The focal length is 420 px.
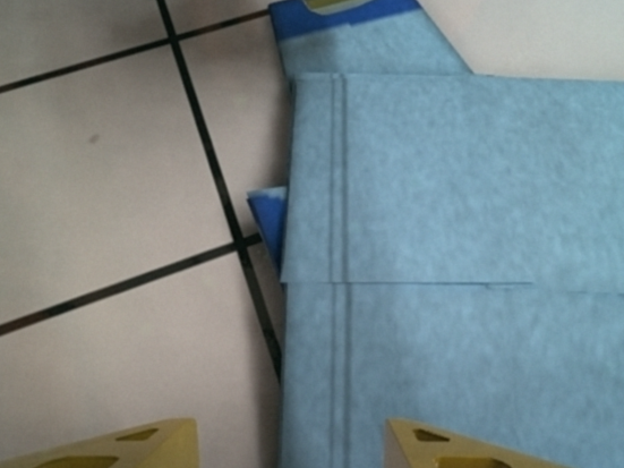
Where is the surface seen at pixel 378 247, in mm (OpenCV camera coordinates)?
(20, 4, 124)

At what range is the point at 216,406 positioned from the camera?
0.451 ft

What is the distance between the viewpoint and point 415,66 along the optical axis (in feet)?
0.556

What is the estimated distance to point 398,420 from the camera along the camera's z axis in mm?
82

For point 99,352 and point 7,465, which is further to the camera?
point 99,352

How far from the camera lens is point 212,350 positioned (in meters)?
0.143

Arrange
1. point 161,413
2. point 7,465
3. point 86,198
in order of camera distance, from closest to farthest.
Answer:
point 7,465, point 161,413, point 86,198

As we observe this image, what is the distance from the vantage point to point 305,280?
123 millimetres

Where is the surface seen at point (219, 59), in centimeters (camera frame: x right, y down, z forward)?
(-4.0, -7.5, 18.0)

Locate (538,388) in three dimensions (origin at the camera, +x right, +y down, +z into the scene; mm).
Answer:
(63, 42, 116)

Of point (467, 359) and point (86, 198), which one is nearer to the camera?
point (467, 359)

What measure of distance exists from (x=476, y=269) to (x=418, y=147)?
0.045m

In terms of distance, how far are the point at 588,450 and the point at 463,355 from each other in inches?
1.60

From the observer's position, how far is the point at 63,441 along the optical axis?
0.136m

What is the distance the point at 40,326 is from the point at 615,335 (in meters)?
0.180

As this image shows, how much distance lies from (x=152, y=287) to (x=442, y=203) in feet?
0.335

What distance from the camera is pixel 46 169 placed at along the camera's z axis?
16.6cm

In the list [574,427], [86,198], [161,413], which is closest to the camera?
[574,427]

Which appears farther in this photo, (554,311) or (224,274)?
(224,274)

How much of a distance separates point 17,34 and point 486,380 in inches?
9.06

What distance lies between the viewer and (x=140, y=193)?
0.161 metres

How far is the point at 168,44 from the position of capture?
0.183 m

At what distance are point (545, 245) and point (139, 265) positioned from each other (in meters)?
0.134
